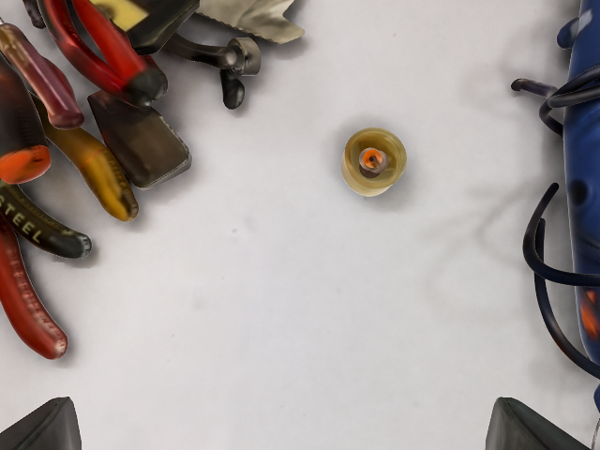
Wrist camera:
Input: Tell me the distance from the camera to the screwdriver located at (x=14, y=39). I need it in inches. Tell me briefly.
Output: The camera is 10.0 inches from the screwdriver located at (x=14, y=39).
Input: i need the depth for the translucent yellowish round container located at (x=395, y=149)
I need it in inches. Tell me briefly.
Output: Close to 10.9 inches.
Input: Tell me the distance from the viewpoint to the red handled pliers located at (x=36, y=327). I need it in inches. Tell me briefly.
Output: Somewhere near 10.3 inches.
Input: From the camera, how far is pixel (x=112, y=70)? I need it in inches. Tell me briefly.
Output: About 10.4 inches.
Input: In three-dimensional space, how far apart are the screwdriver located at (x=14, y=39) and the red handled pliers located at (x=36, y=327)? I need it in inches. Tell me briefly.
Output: About 5.2 inches, straight-line.
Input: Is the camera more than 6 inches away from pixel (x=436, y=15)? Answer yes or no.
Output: yes
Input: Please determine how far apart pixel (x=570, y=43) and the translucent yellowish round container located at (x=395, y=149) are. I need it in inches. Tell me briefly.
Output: I get 4.1 inches.
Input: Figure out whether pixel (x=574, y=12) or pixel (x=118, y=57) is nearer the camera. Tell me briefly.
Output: Closer: pixel (x=118, y=57)
